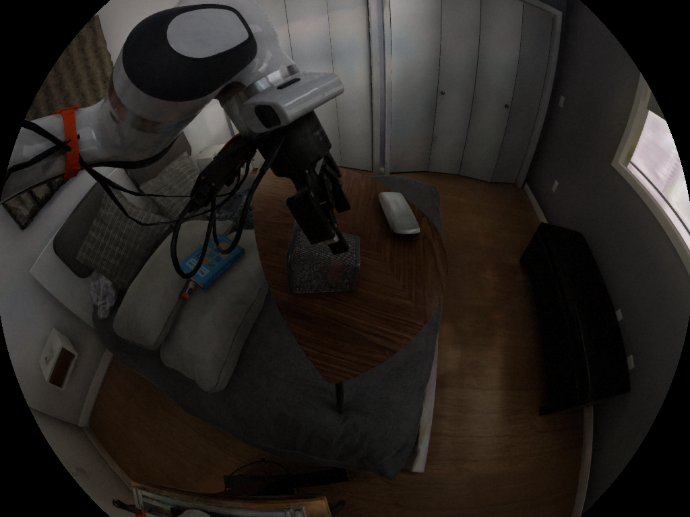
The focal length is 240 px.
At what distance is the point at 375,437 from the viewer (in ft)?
2.036

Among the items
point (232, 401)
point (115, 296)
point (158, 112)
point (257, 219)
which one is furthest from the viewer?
point (115, 296)

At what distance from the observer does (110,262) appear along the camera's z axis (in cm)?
88.8

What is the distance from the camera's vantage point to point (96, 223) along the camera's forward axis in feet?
2.776

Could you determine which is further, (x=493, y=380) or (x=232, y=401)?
(x=493, y=380)

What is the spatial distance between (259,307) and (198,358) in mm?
321

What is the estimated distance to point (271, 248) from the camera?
48.4cm

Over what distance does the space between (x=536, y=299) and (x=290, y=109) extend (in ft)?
5.872

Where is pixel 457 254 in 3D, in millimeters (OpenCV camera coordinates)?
(861, -33, 1702)

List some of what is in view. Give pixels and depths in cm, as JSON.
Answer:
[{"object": "glasses case", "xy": [400, 219], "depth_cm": 48.9}, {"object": "grey mesh penholder", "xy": [292, 279], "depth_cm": 36.4}]

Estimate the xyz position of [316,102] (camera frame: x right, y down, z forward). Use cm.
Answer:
(-2.2, -12.0, 15.8)

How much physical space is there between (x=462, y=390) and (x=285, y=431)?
967 millimetres

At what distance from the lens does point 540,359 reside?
109.5cm

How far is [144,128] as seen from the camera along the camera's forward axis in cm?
11.5

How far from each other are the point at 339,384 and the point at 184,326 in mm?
578

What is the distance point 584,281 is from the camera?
0.922 m

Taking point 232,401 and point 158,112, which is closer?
point 158,112

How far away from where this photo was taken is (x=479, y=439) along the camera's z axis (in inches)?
34.70
